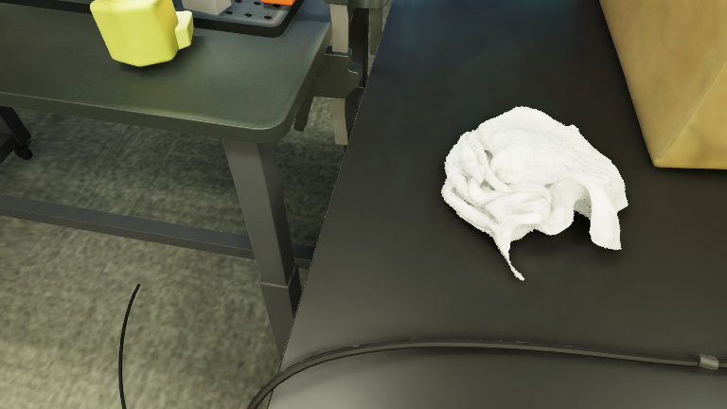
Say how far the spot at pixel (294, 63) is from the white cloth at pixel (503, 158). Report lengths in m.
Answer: Best guess: 0.235 m.
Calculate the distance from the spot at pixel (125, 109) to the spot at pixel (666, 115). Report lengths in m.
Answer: About 0.530 m, straight-line.
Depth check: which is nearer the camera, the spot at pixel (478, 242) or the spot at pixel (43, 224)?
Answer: The spot at pixel (478, 242) is closer to the camera.
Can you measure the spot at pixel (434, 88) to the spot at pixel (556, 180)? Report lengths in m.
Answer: The distance is about 0.216 m.
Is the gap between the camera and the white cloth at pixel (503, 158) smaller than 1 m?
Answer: Yes
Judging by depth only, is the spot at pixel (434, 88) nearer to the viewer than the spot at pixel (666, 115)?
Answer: No
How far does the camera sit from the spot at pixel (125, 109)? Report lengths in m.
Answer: Approximately 0.498 m.
